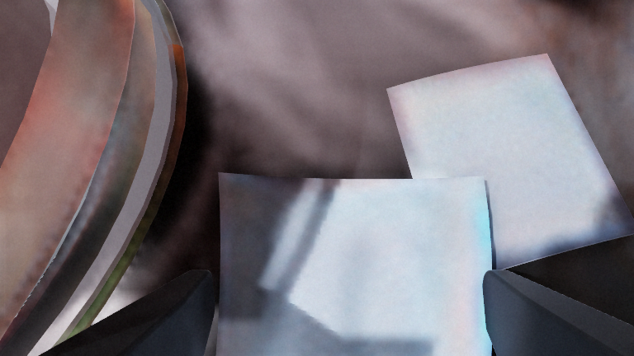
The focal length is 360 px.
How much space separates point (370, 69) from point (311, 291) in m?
0.06

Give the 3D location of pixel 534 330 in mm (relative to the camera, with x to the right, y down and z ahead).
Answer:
(34, 24, 57)

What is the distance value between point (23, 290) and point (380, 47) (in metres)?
0.09

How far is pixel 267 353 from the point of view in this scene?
75 millimetres

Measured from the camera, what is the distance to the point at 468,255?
0.249ft

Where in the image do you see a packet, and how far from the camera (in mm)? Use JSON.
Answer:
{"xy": [487, 122], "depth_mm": 87}

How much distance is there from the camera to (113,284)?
0.07 metres

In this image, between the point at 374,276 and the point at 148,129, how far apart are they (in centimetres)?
5.4

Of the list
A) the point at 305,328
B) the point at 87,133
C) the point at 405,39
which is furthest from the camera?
the point at 405,39

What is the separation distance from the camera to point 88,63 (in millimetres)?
50

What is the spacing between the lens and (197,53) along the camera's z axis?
95 mm

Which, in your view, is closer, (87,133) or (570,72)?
(87,133)

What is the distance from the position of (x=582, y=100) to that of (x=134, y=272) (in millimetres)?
117

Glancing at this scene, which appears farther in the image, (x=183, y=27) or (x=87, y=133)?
(x=183, y=27)

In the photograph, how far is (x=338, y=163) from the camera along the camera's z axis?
3.43 inches

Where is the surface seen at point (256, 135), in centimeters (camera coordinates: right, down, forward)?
(-1.5, -1.1, 8.9)

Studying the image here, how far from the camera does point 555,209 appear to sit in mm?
81

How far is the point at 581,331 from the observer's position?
4.9cm
